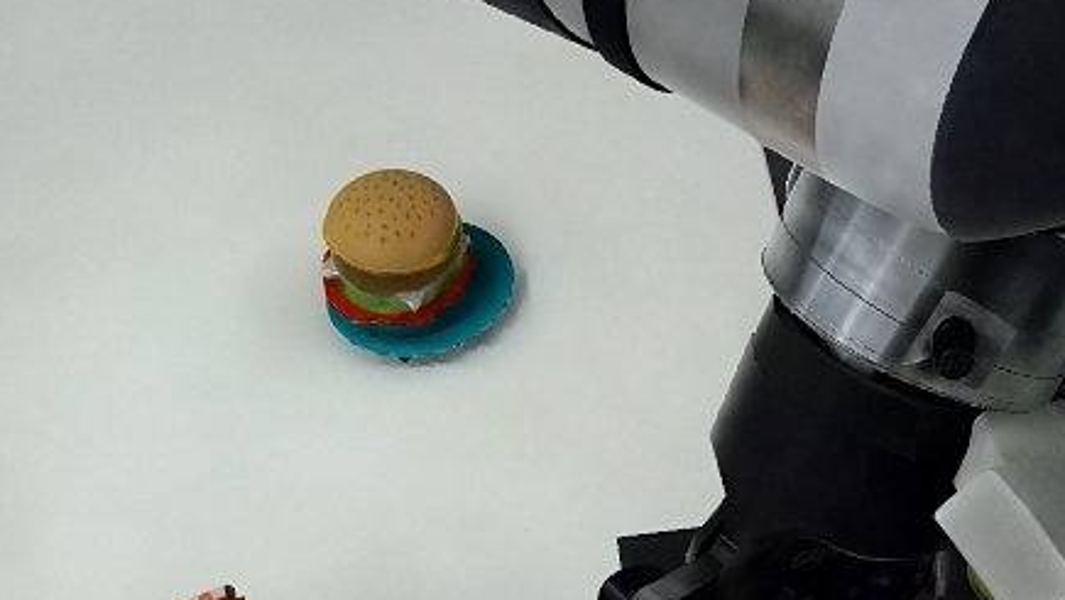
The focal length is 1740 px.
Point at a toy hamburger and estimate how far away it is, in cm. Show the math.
Position in the image: (419, 233)
Opposite edges: (396, 168), (396, 328)
Apparent span = 328 − 168 = 160 px
Actual span ≈ 8.0 cm
Distance from the camera = focal length × actual span / apparent span = 1740 × 8.0 / 160 = 87.0 cm
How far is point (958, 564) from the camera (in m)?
0.668
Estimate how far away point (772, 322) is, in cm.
47.4
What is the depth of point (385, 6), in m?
1.070
